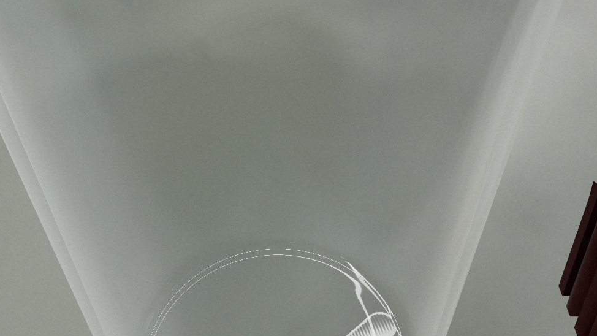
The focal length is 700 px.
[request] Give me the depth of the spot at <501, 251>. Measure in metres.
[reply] The spot at <501, 251> sits about 0.206 metres away.
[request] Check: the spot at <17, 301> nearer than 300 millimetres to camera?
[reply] Yes
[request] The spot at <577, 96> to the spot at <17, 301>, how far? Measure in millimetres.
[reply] About 195 millimetres, straight-line.
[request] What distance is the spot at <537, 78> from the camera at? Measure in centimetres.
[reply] The depth is 25.5 centimetres.
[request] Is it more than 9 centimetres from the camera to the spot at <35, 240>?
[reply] Yes
